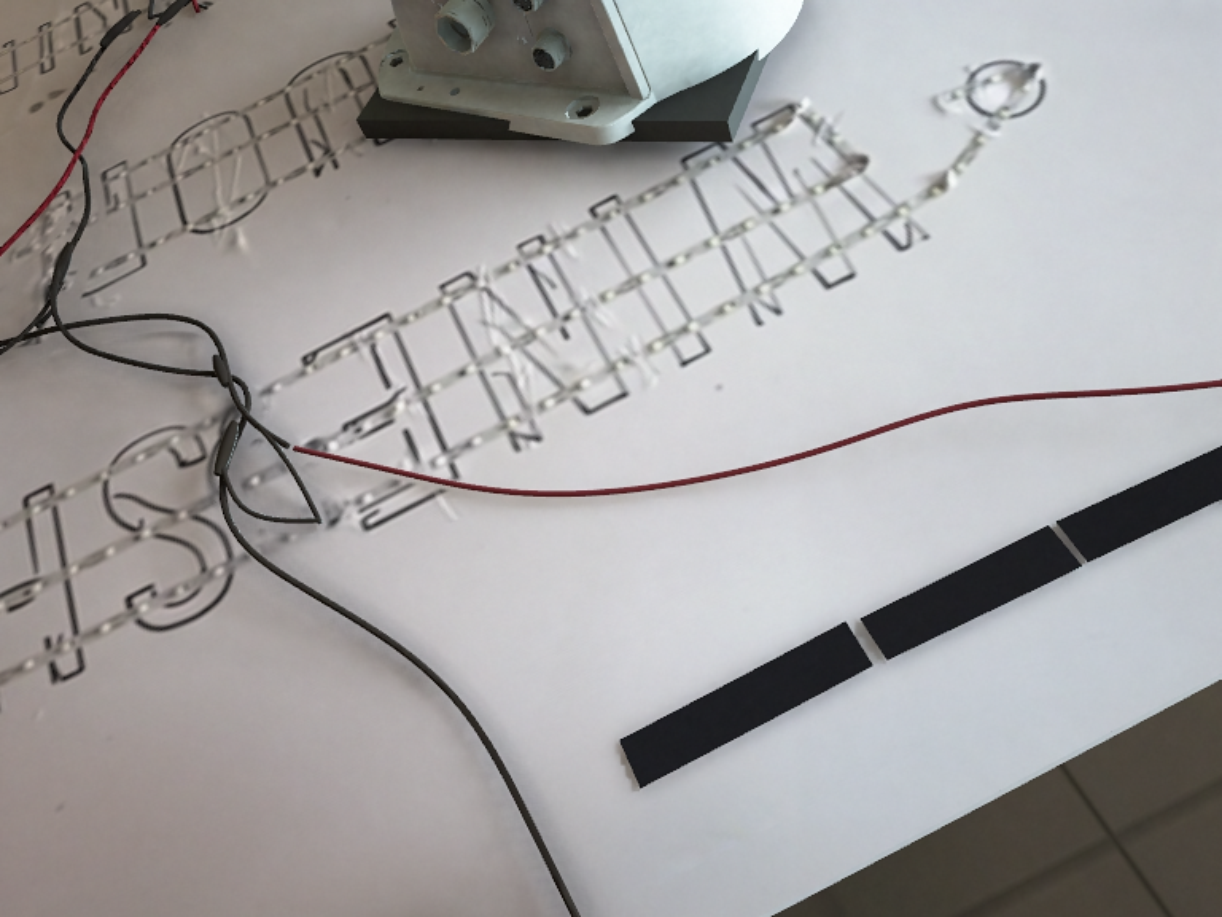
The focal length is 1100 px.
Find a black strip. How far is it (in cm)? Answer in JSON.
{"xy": [678, 729], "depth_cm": 39.5}
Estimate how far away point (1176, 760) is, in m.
1.18
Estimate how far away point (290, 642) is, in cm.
44.4
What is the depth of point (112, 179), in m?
0.62
